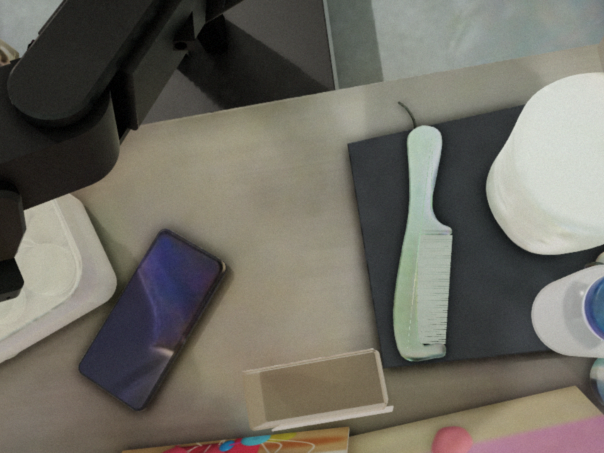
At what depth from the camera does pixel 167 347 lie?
0.56 meters

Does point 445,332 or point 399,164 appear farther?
point 399,164

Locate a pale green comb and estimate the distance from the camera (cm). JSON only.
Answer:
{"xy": [429, 287], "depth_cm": 53.2}

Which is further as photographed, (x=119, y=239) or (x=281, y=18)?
(x=281, y=18)

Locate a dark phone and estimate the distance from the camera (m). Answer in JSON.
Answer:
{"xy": [137, 372], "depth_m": 0.560}

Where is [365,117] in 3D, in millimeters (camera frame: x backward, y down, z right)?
(-584, -101, 59)

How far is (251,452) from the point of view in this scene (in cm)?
50.8

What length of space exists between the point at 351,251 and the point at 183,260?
153 millimetres

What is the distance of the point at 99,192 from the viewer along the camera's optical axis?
61.1 centimetres

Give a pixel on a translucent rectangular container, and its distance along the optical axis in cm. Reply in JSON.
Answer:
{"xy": [357, 391], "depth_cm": 53.3}

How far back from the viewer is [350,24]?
1.67 m

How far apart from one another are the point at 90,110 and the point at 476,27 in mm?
1463

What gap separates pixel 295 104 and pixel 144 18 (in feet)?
0.85

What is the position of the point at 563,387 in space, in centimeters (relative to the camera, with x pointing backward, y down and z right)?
(-51.1, 13.1, 21.2)

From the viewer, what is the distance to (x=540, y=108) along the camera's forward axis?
40.7cm

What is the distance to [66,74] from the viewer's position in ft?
1.08

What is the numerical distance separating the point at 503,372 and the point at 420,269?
0.11 metres

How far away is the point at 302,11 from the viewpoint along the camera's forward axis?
1.44m

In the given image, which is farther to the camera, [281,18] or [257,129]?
[281,18]

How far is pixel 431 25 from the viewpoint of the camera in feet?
5.36
